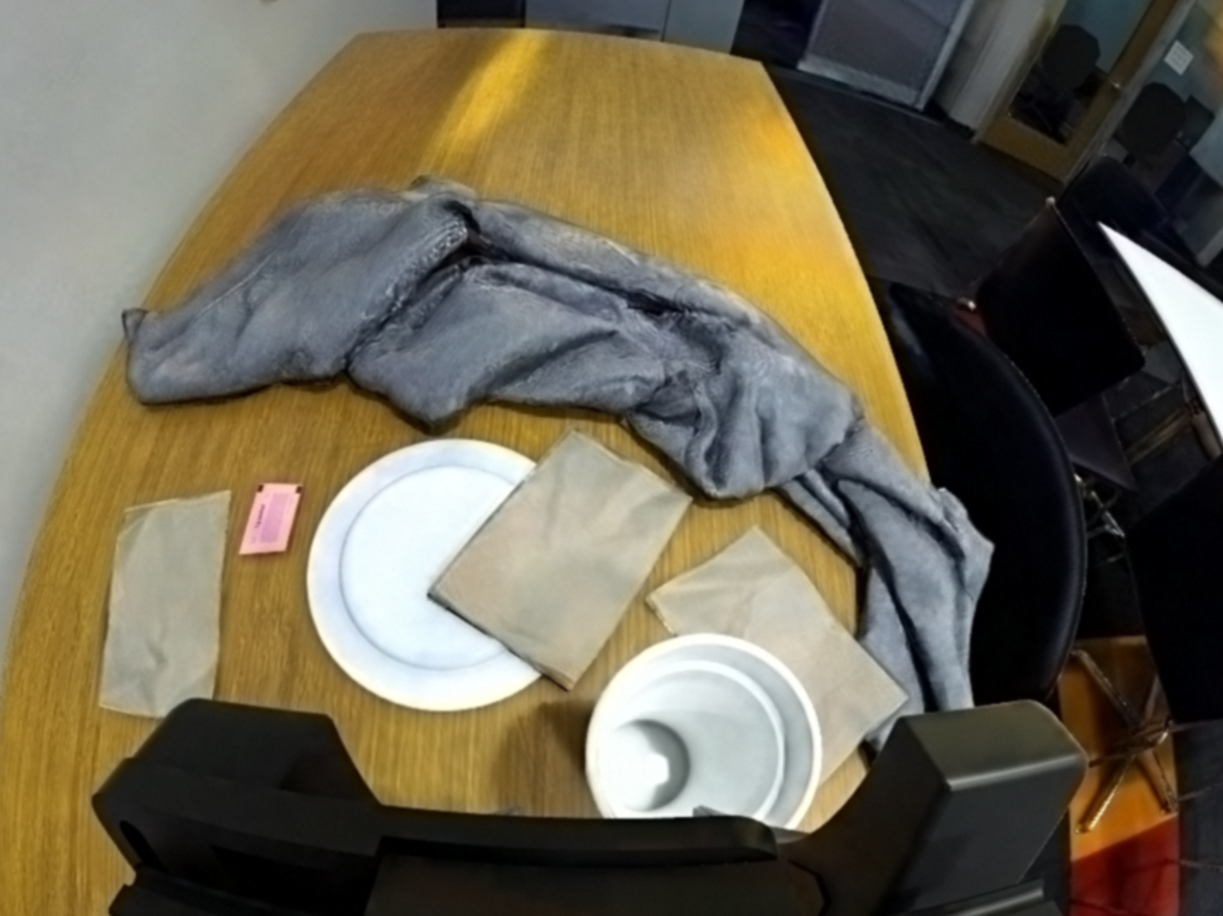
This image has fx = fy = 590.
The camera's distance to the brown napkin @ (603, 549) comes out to 0.38 m.
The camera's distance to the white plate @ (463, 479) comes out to 0.39 m.
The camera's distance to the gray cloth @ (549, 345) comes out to 0.40 m.
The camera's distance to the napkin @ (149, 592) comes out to 0.33 m.
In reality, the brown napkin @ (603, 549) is 0.11 m wide.
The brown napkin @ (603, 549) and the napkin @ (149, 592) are 0.33 m apart.
